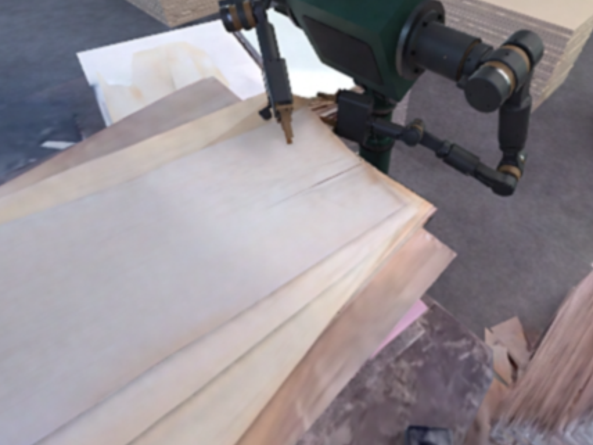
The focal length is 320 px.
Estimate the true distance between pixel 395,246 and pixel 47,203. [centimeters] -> 74 centimetres
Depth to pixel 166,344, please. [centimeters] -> 58 centimetres
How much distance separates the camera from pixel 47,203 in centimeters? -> 80 centimetres
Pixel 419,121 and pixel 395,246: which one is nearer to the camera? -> Pixel 395,246
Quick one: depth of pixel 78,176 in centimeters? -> 85 centimetres
